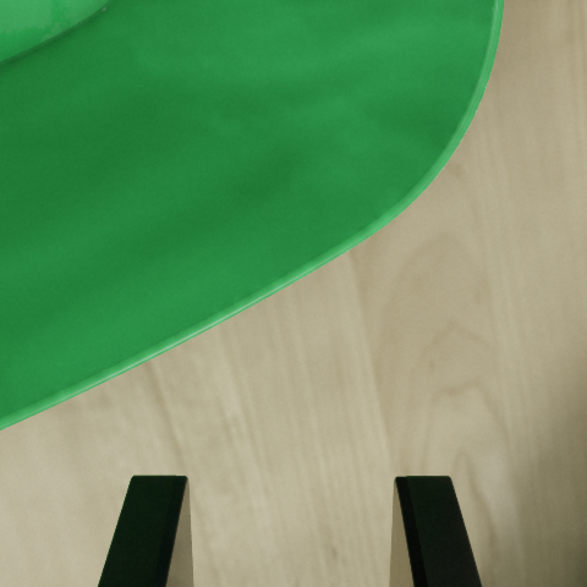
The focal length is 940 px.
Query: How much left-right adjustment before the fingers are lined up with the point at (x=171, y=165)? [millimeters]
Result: Left by 26 mm.
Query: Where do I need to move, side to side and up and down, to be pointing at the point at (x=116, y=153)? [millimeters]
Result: Left by 39 mm / up by 31 mm.
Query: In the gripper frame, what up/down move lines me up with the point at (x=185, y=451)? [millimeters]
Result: Down by 63 mm.
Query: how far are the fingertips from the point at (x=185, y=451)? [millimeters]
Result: About 160 mm.
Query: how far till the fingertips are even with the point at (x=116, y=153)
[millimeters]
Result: About 102 mm.
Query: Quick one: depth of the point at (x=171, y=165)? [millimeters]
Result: About 200 mm.
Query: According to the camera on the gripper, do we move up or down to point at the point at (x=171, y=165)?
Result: Up.
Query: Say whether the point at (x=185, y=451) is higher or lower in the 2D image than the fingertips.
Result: Higher.
